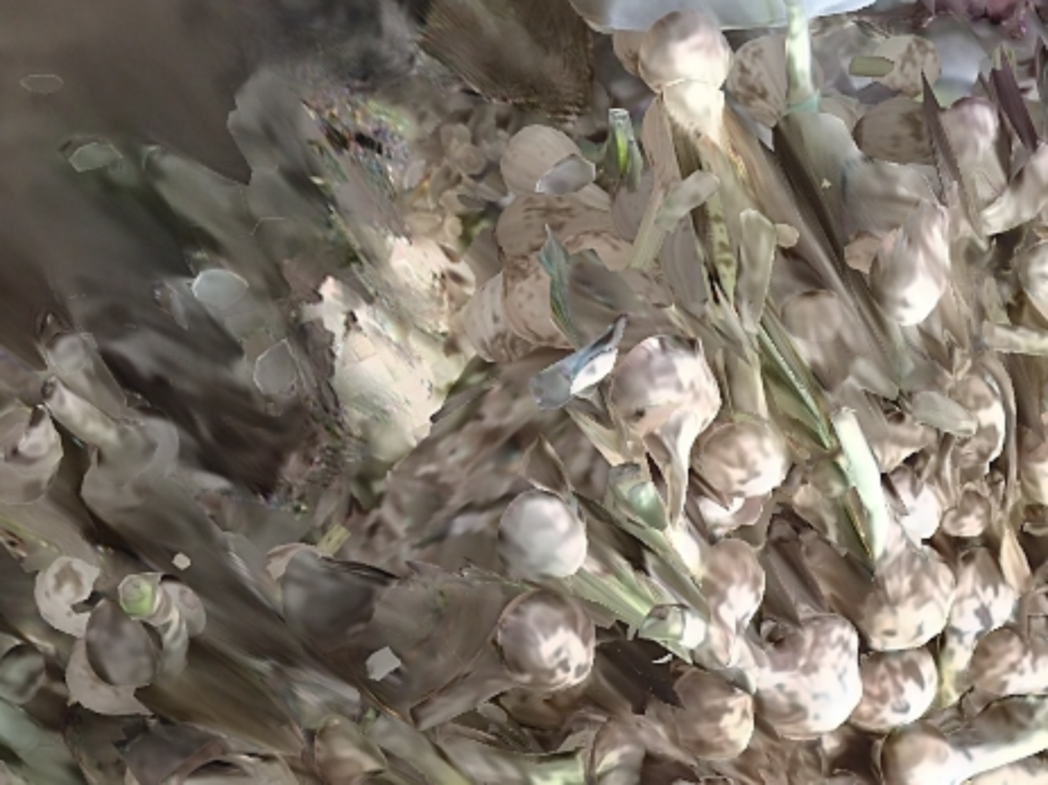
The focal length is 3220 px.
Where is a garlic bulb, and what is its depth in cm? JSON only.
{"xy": [813, 686], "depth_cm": 144.4}
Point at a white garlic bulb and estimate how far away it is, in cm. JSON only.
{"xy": [942, 754], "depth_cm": 148.0}
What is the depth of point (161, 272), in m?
1.622
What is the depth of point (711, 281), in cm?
149.4
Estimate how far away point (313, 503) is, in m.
1.573
